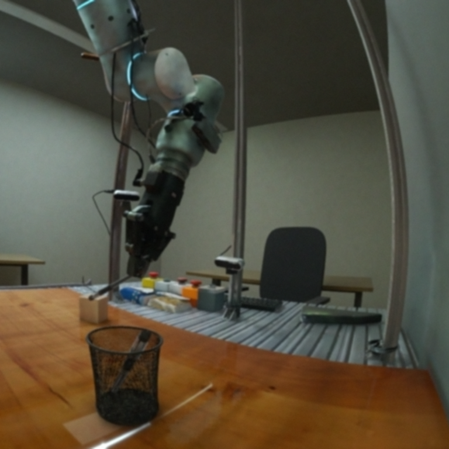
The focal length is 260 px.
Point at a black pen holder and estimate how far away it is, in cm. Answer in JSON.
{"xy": [131, 419], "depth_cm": 24.6}
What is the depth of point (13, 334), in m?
0.421
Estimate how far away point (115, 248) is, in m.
0.870
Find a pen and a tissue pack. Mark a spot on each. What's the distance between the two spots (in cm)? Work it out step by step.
Pen: at (135, 348), depth: about 24.3 cm
Tissue pack: at (177, 305), depth: about 80.9 cm
Difference across the image: about 13.2 cm
Depth difference = 80.9 - 24.3 = 56.6 cm
Total distance = sqrt(difference across the image^2 + depth difference^2) = sqrt(13.2^2 + 56.6^2) = 58.1 cm
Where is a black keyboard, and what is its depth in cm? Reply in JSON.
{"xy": [273, 307], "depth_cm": 83.6}
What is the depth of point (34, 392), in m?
0.253
